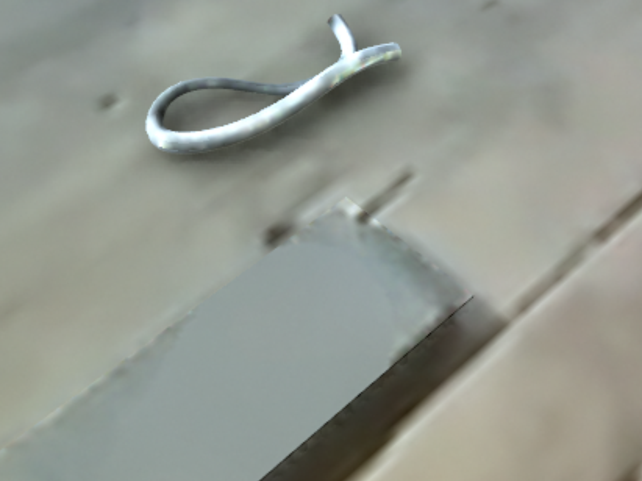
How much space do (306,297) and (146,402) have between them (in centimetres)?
3.9

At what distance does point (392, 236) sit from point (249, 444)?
0.06 m

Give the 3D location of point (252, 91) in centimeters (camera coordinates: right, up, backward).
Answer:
(-1.6, 3.4, -24.8)

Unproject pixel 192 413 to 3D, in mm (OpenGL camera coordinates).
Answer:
(-24, -33, -204)

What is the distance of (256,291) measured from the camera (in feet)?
0.72

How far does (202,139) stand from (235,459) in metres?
0.07

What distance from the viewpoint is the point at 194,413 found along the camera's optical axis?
0.669 ft

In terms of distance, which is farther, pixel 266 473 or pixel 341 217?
pixel 341 217

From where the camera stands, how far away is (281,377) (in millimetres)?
210

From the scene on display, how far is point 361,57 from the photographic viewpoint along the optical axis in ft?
0.82

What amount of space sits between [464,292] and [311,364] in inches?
1.47

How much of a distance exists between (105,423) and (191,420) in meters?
0.02

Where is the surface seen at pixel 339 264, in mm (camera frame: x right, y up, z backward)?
(4, -5, -226)

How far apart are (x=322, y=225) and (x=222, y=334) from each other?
34 mm

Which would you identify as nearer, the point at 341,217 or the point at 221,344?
the point at 221,344

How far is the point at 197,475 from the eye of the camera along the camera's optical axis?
0.20 m

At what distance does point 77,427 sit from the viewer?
0.655 ft

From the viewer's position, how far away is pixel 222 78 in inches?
9.71

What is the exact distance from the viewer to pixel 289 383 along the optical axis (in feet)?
0.69

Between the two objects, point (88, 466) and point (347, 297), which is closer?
point (88, 466)

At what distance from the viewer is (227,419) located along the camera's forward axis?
0.669 feet
